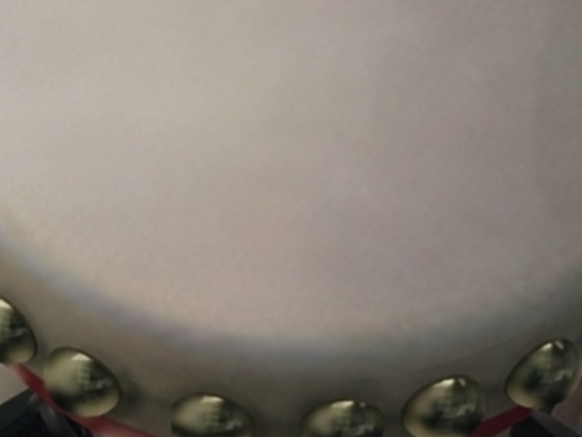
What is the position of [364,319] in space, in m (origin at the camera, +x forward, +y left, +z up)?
(0.054, -0.007, -0.010)

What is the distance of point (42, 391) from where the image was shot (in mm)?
71

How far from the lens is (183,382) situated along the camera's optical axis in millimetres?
57

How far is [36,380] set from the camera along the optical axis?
0.069m

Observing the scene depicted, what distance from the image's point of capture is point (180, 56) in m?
0.062

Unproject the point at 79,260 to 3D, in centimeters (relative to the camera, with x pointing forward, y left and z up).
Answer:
(5.5, 2.2, -0.4)

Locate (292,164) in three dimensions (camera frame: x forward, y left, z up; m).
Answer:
(0.058, 0.000, 0.006)

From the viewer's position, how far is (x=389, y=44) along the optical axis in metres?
0.063

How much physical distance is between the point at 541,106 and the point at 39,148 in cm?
5.5

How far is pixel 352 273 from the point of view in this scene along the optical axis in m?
0.055

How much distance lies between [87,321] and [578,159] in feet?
0.181

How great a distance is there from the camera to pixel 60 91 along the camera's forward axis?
60 millimetres

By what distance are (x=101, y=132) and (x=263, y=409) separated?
0.035 metres

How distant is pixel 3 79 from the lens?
60 millimetres

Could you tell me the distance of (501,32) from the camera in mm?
64

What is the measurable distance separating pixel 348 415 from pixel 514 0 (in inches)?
2.01

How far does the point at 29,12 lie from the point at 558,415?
154mm

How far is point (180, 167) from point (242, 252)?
0.012m
